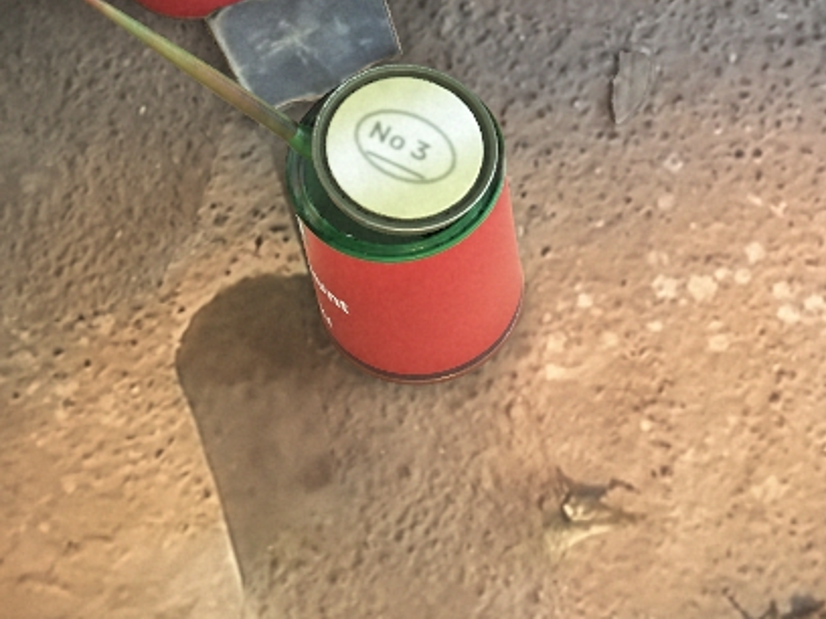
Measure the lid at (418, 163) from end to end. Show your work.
True size: about 7.6 cm
Edge pixels: (340, 84), (467, 212)
Size in pixels = sqrt((467 - 340)^2 + (212 - 84)^2) = 180 px
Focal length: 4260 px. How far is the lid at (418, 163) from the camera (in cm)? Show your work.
Depth = focal length * true size / size in pixels = 4260 * 7.6 / 180 = 179.9 cm
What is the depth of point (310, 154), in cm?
173.6
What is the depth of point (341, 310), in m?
1.78
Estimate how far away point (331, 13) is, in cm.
191.3
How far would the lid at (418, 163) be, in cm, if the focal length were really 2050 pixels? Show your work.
Depth = focal length * true size / size in pixels = 2050 * 7.6 / 180 = 86.6 cm
